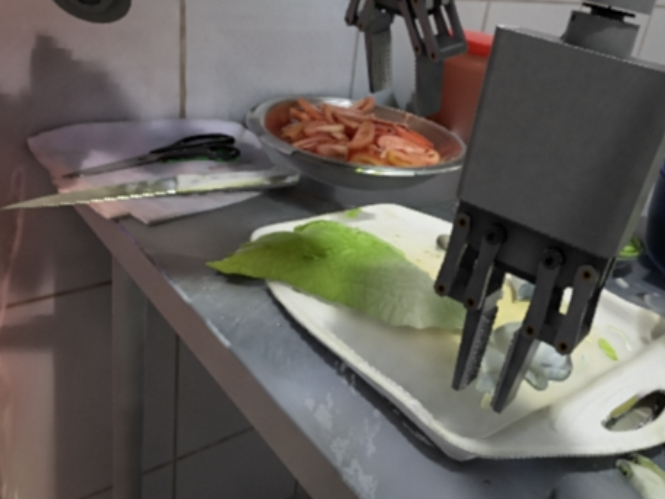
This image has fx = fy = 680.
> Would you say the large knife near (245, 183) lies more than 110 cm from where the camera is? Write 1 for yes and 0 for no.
0
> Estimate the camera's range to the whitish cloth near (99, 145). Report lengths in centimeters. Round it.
77 cm
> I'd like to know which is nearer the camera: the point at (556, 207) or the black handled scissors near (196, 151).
the point at (556, 207)
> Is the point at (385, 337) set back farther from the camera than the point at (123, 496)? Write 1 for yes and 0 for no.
0
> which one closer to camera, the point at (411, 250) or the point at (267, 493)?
the point at (411, 250)
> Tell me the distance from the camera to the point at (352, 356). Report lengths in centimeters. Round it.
47 cm
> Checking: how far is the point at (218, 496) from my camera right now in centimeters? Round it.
120 cm
